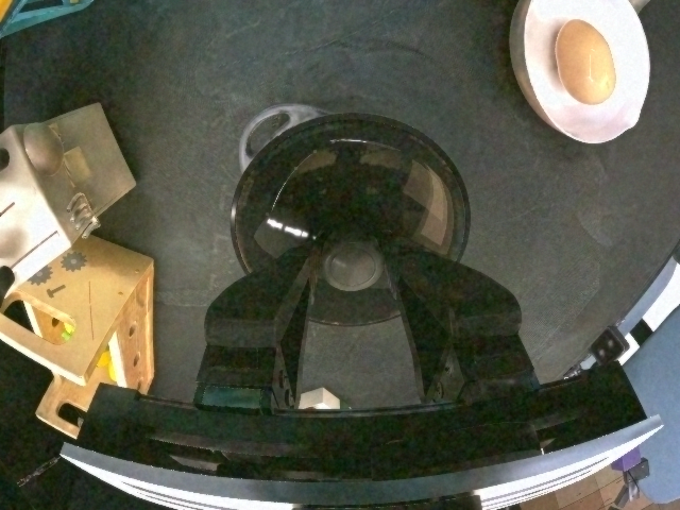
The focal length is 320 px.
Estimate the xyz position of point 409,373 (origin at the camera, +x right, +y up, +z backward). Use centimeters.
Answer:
(7.7, -13.1, -33.1)

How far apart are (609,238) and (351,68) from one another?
27.9 cm

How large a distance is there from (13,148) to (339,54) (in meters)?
0.183

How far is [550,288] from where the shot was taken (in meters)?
0.265

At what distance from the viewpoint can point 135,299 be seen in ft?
0.731

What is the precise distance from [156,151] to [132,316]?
0.135m

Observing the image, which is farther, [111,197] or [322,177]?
[111,197]

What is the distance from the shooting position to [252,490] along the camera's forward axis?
0.119 feet

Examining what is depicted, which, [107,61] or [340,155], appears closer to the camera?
[340,155]

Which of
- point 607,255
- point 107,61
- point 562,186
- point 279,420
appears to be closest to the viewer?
point 279,420

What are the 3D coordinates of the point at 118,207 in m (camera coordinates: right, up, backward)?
(-0.182, 0.039, -0.217)

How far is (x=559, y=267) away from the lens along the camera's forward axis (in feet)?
0.824

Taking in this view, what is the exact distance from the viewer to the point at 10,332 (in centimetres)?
12.7

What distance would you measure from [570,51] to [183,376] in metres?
0.480

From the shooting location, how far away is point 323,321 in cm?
17.7

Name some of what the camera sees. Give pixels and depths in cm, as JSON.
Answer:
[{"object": "toy egg", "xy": [592, 56], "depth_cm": 11.8}]

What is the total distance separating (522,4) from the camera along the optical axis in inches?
4.66

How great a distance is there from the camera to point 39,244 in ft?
0.355
